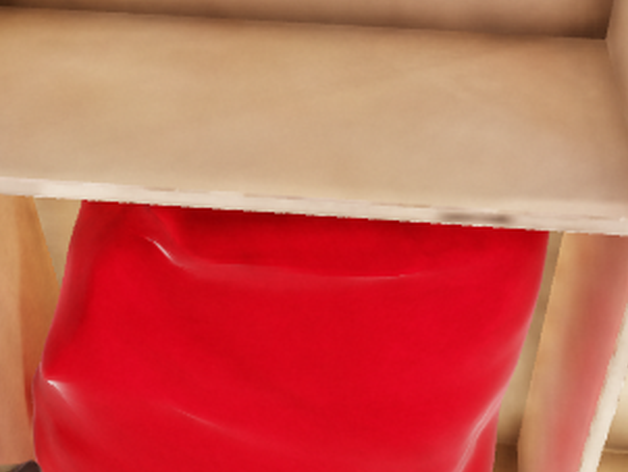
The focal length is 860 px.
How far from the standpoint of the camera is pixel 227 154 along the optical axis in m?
0.116

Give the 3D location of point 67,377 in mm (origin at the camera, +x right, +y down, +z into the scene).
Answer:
(-39, 22, 142)

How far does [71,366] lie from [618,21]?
0.101m

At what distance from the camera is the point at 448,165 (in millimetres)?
113

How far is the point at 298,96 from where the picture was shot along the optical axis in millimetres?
126

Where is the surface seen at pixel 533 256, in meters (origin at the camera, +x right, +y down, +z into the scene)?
(0.030, 0.003, 0.118)

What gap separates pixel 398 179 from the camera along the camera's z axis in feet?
0.364

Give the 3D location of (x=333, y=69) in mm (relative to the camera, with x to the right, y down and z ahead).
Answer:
(3, -26, 132)

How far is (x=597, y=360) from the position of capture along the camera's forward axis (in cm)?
12.8

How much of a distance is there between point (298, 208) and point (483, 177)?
24 mm

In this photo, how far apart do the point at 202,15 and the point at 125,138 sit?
36 millimetres

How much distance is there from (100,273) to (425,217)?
0.052 m

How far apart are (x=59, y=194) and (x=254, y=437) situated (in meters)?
0.052

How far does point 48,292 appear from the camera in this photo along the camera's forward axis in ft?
0.621

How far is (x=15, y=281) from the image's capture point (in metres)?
0.173

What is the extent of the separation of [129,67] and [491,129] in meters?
0.056

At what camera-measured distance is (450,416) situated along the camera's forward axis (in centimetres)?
13.4

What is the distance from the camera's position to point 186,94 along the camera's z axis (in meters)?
0.127
